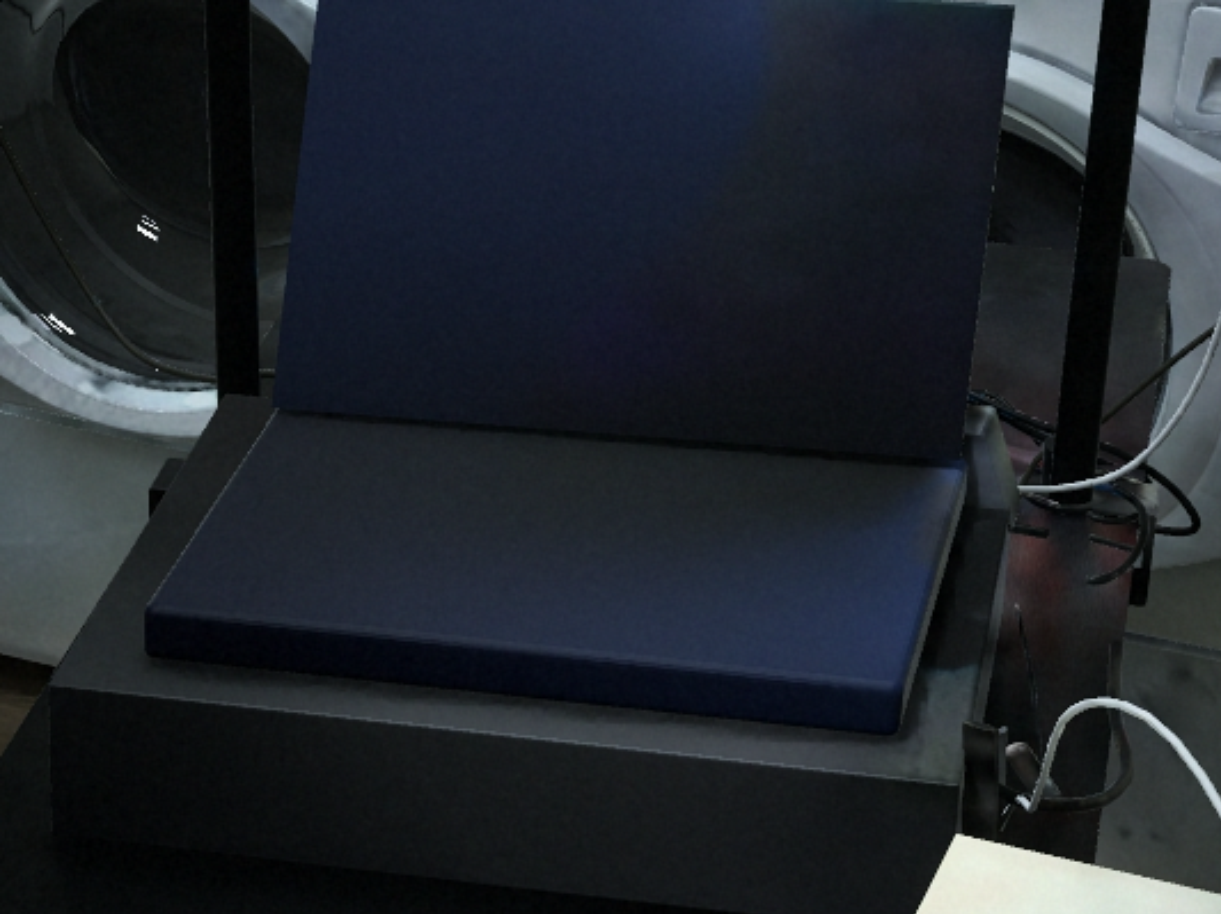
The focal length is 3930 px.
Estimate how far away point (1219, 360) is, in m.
3.07
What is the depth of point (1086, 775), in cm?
219.3
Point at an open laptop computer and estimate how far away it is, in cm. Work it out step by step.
Position in the image: (617, 484)
Opposite edges: (284, 300), (971, 373)
Apparent size = sqrt((971 - 284)^2 + (373 - 300)^2) = 691 px
Actual size: about 39.6 cm
Depth = focal length * actual size / apparent size = 3930 * 39.6 / 691 = 225.2 cm
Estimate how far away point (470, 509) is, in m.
2.17
